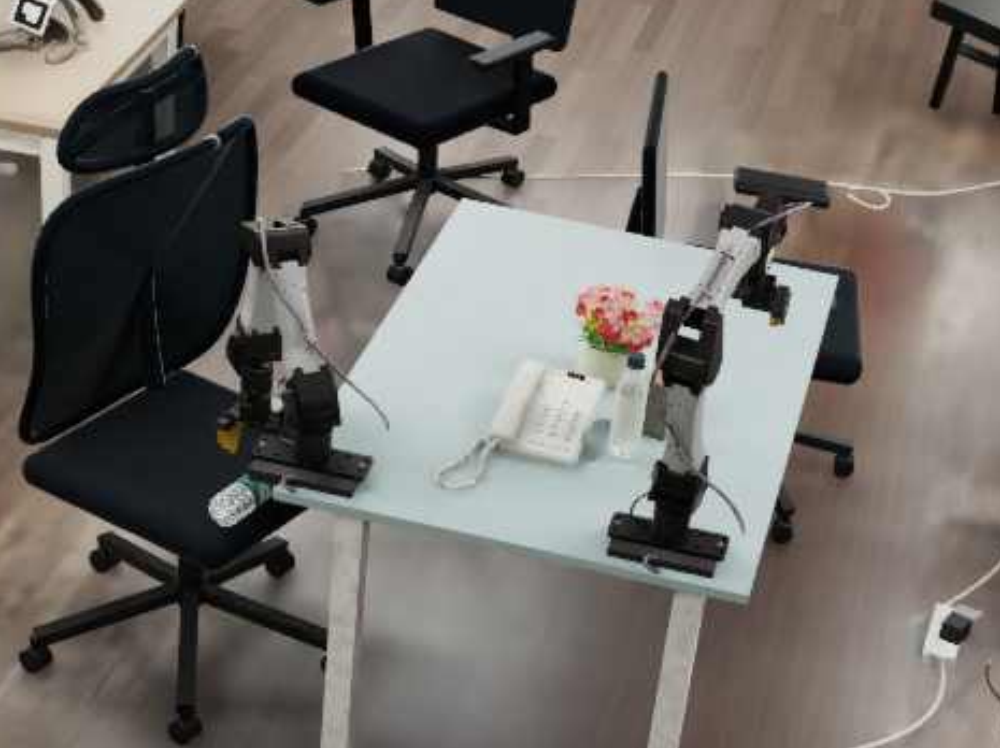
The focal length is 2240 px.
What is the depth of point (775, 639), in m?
4.821
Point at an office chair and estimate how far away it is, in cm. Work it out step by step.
Location: (121, 312)
Edge pixels: (94, 92), (188, 743)
Span in pixels = √((188 − 94)² + (743 − 92)²) = 658 px
Real span ≈ 122.8 cm
Depth = focal length × real span ÷ span in pixels = 2240 × 122.8 ÷ 658 = 418.0 cm
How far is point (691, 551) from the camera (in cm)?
369.7
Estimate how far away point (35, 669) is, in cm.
439.0
